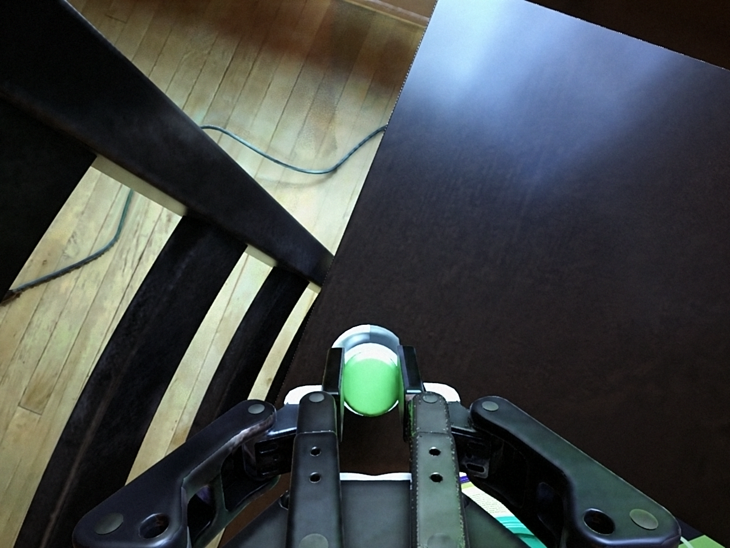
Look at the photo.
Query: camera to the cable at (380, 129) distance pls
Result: 114.1 cm
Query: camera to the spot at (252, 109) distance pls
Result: 115.9 cm
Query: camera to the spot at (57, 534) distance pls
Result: 22.4 cm
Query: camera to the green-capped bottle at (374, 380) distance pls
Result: 17.5 cm
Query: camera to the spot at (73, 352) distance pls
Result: 106.7 cm
